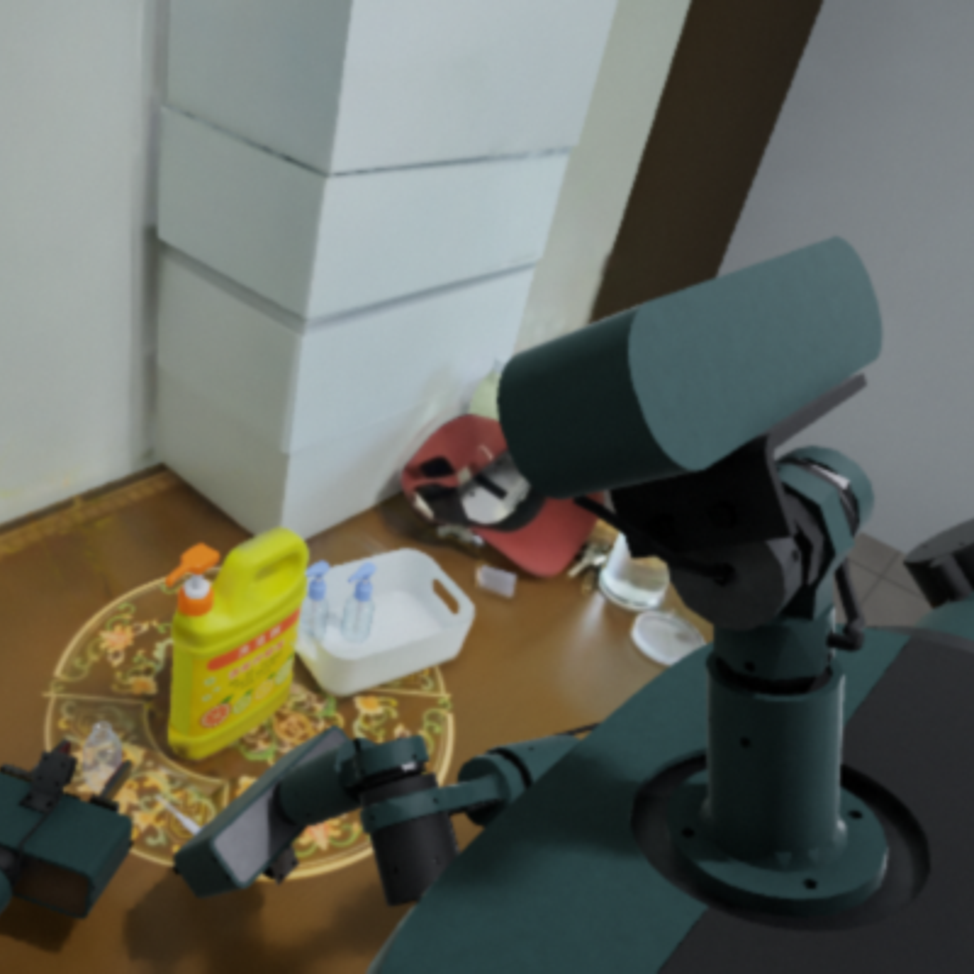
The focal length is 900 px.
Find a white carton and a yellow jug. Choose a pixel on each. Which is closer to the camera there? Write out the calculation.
White carton: at (471, 220), depth ≈ 115.4 cm
Yellow jug: at (254, 639), depth ≈ 86.1 cm
Comparison: 86.1 < 115.4
Closer to the camera: yellow jug
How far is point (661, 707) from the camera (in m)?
0.379
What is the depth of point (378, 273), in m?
1.063
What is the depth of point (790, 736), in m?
0.272
